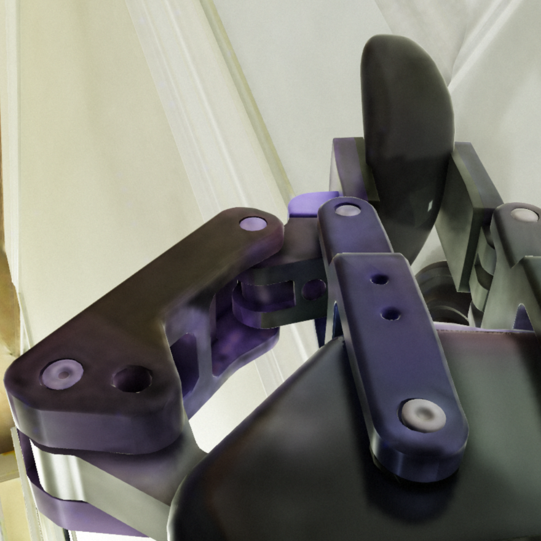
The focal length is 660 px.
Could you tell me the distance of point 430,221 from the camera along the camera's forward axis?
0.161 metres

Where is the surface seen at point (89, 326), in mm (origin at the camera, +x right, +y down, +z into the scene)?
(-26, 8, 95)

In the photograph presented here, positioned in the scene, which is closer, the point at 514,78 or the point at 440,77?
the point at 440,77

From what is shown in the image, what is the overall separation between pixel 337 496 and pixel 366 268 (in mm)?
38

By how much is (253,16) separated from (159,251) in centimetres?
24.0

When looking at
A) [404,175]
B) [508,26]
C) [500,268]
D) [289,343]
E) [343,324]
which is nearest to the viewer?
[343,324]

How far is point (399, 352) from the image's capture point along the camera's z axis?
85 mm

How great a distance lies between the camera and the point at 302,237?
128 millimetres

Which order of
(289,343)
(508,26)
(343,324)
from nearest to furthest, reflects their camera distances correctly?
(343,324), (508,26), (289,343)

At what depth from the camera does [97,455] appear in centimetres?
8.7

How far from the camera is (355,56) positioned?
0.822ft

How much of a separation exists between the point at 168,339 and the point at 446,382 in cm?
4.2

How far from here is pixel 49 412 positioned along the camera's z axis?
83 mm

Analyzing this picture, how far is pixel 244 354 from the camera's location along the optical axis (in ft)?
0.413

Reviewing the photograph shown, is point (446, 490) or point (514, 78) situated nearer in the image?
point (446, 490)

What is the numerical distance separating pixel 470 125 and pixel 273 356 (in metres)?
0.164

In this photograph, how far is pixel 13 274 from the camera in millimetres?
1640

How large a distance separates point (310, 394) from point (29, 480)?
0.044 metres

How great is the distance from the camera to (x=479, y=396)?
8.8 cm

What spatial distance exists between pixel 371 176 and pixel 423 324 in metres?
0.062

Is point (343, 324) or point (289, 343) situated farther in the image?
point (289, 343)

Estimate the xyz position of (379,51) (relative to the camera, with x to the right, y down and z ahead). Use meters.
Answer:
(0.025, -0.050, 0.150)

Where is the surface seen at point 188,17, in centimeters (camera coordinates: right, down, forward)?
(-4.7, -14.4, 37.7)
